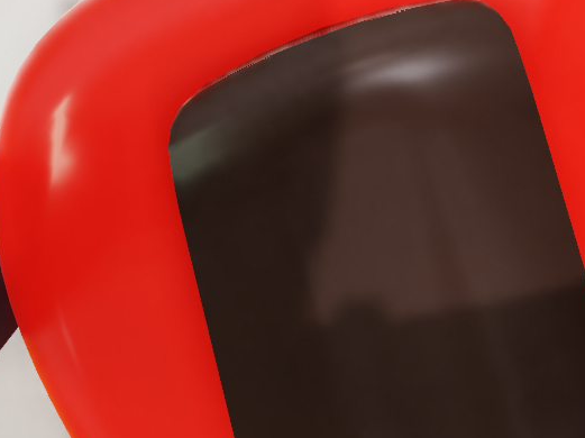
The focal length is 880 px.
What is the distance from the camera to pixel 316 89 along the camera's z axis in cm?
6.9

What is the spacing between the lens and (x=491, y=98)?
6.9cm

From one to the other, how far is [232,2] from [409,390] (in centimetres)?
3.9

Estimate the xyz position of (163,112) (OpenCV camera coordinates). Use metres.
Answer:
(-0.011, -0.009, 0.078)

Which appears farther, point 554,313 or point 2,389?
point 2,389

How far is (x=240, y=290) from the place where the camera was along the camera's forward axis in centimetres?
7.7

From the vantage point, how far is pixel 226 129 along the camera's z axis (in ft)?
0.233

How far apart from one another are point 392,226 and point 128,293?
0.088ft

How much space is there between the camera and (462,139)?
0.231 feet

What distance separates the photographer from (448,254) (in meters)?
0.075

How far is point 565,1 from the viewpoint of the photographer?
0.241 ft

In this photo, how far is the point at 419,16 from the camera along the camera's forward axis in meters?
0.069

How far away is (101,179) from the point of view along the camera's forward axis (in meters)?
0.081

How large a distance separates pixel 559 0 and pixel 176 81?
0.033 m

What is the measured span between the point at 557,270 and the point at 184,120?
0.114ft

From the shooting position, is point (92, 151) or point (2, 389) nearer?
point (92, 151)

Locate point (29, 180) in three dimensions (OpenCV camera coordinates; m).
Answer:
(-0.024, -0.004, 0.082)

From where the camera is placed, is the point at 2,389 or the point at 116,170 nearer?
the point at 116,170

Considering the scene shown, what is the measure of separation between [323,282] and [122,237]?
2.0cm

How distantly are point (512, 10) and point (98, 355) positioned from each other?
50 mm

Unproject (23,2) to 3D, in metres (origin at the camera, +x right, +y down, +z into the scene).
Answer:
(-0.036, -0.028, 0.117)
